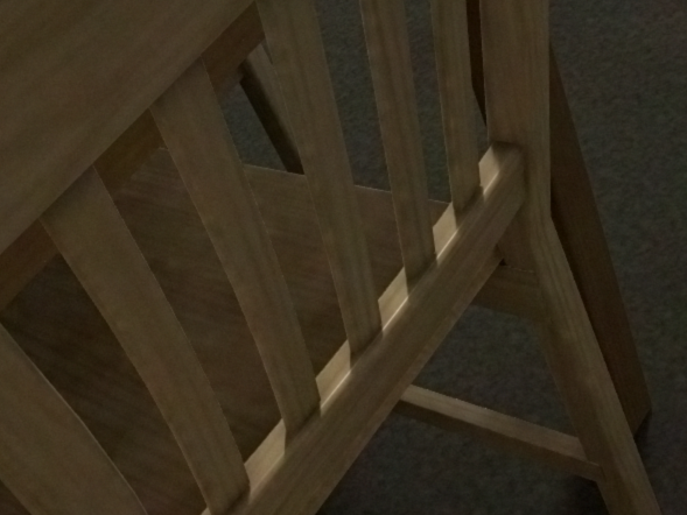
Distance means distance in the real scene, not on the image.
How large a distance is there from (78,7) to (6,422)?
15.1 cm

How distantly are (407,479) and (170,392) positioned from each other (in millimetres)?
802

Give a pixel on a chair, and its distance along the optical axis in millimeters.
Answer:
(193,470), 563 millimeters

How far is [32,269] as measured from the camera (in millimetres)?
614

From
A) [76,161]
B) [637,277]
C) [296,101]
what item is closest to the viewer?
[76,161]

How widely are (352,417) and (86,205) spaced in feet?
0.914

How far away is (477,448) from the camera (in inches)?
50.43

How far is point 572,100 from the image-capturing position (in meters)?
1.665

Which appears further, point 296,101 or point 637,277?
point 637,277

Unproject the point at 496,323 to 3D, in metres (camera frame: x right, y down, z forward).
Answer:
(0.179, 0.078, 1.405)

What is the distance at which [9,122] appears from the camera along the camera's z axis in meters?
0.352

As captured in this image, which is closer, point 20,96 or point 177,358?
point 20,96

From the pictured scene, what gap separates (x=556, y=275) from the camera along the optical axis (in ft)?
2.742

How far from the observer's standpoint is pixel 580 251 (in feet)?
3.472

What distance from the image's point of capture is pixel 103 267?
0.440 m

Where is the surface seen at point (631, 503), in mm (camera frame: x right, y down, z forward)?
(236, 202, 985)

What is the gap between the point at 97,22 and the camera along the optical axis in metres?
0.365

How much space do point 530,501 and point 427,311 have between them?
22.87 inches
